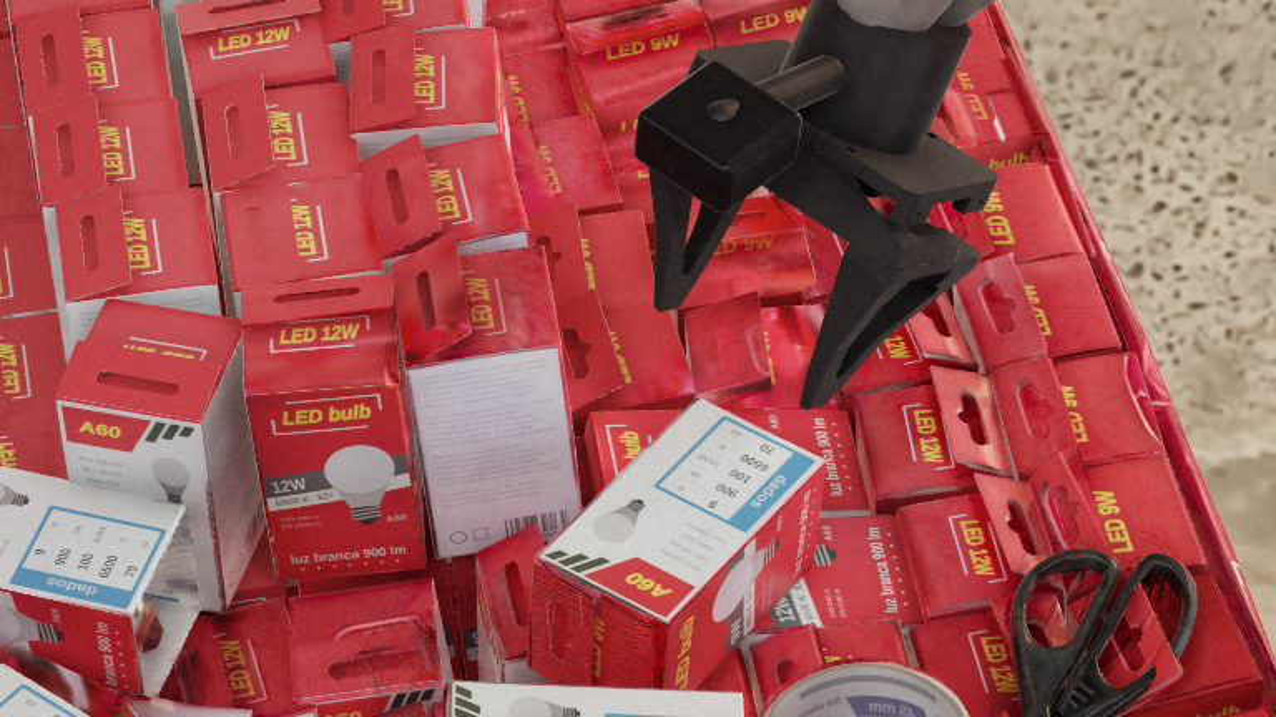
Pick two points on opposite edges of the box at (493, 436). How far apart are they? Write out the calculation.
True span ≈ 11.2 cm
Edge pixels: (468, 255), (508, 535)
Span in pixels = √((508 - 468)² + (535 - 255)²) = 283 px
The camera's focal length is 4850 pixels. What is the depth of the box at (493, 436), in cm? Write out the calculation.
Distance from the camera = focal length · true span / span in pixels = 4850 · 11.2 / 283 = 191.9 cm
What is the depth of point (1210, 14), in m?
3.565
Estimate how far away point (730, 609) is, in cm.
180.8
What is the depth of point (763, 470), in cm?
181.9
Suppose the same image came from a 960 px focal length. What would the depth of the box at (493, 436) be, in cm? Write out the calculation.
Distance from the camera = focal length · true span / span in pixels = 960 · 11.2 / 283 = 38.0 cm
